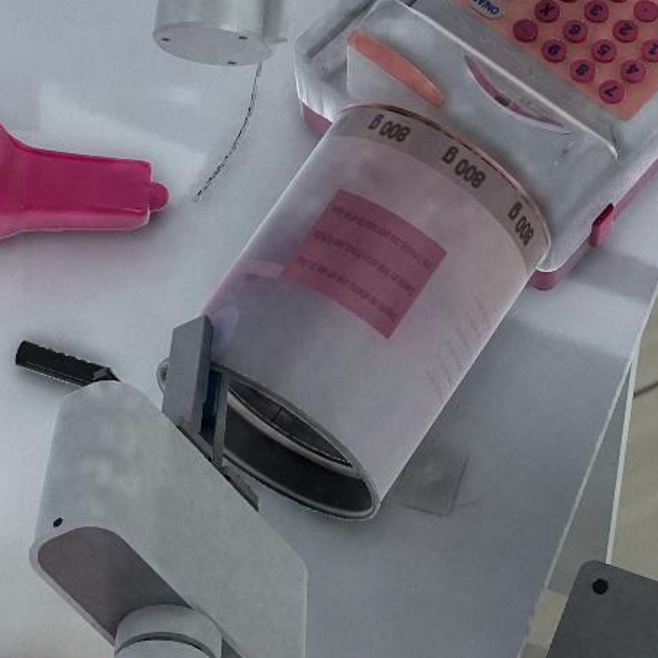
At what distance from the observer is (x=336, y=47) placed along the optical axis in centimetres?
153.2

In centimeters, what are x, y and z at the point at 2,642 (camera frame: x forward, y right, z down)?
(148.3, -16.3, 15.7)

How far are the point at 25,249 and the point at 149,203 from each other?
0.235ft

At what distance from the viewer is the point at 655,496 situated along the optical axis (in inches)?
98.76

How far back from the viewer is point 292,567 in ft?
4.494

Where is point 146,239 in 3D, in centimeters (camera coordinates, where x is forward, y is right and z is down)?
(157.5, -9.7, -4.8)

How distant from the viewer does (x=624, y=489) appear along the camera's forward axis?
8.243ft

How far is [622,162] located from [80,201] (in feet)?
0.930

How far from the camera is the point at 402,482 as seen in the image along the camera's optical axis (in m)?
1.511

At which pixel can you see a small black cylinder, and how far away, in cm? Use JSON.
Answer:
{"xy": [54, 363], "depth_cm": 153.1}

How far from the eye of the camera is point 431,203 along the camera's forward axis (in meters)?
1.438

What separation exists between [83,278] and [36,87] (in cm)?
12.0

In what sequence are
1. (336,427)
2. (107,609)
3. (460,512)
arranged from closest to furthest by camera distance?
(107,609) → (336,427) → (460,512)

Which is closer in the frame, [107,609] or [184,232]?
[107,609]

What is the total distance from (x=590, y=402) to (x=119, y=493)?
0.349m

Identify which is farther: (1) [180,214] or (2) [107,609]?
(1) [180,214]

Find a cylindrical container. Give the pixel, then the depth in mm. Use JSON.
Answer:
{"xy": [402, 255], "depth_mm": 1427}

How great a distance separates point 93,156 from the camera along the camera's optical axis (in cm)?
157.0

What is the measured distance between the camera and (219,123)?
5.259 feet
